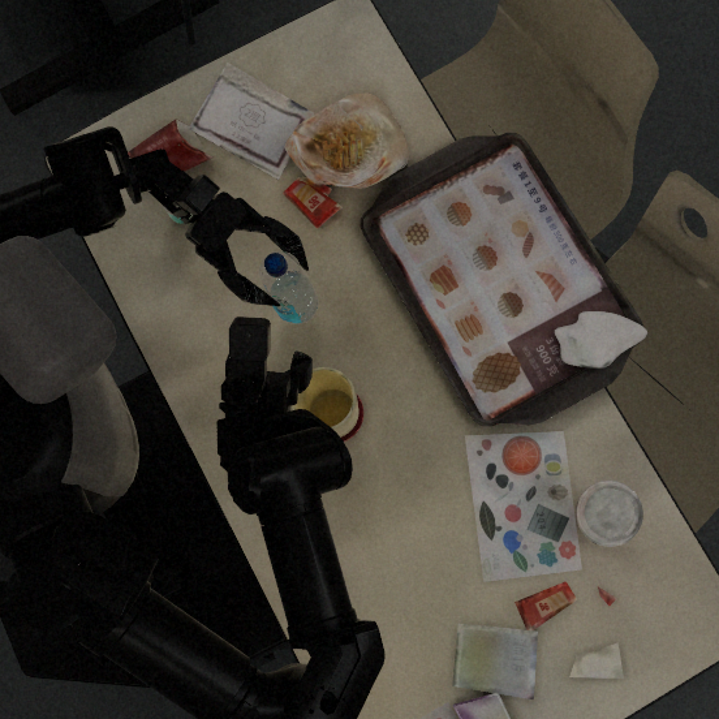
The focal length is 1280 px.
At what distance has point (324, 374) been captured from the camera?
186.0 centimetres

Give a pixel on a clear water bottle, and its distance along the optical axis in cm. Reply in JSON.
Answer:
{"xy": [281, 288], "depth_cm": 178.1}

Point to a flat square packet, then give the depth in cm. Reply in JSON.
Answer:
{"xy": [486, 668], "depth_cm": 181.2}

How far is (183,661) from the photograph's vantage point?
52.91 inches

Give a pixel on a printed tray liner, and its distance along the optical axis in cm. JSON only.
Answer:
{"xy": [499, 296], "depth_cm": 194.6}

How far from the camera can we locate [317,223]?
79.09 inches

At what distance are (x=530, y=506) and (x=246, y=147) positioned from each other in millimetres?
726

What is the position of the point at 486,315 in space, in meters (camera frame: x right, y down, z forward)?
(0.193, -0.066, 1.941)

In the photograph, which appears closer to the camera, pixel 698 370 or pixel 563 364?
pixel 563 364

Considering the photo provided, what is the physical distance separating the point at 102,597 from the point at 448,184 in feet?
3.161

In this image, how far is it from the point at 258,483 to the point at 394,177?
0.747 m

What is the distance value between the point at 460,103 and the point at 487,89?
0.058 m

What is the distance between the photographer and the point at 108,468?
4.729 feet

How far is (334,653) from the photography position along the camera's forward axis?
137.0 centimetres

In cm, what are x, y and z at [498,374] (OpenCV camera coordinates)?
(20.8, 2.2, 191.7)

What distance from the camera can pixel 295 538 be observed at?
1416mm

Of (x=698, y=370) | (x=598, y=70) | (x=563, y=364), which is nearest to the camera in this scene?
(x=563, y=364)

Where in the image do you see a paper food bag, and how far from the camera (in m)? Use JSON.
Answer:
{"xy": [306, 147], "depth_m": 1.984}

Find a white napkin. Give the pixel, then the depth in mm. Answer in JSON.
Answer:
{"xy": [580, 339], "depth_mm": 1886}

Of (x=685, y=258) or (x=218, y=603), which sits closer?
(x=685, y=258)

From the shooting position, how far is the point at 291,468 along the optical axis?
142.3cm

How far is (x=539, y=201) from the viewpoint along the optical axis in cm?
197.6
